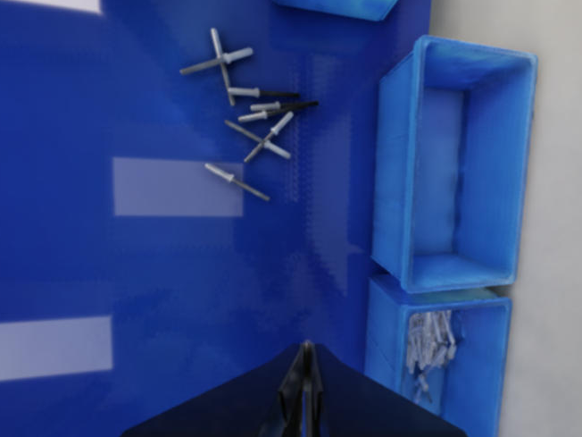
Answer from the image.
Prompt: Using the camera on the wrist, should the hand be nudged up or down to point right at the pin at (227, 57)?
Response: Up

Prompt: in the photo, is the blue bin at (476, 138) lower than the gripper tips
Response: No

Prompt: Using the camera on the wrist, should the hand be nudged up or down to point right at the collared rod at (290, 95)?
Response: Up

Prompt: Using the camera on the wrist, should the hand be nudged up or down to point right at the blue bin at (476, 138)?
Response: Up

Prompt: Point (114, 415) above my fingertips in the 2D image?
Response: No

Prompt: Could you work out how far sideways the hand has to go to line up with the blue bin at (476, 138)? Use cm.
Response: Right: 12.7 centimetres

